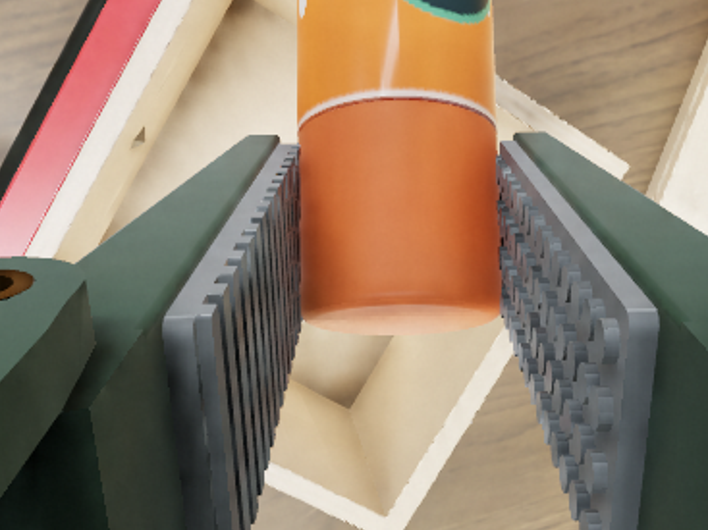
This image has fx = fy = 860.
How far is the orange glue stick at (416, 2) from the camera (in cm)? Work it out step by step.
True size ≈ 2.6 cm
Edges: (297, 2), (491, 2)
Apparent size = 491 - 297 = 194 px
Distance from the camera = focal length × true size / apparent size = 860 × 2.6 / 194 = 11.5 cm
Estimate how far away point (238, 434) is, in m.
0.06
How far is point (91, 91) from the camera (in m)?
0.19
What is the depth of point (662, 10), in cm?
29.4
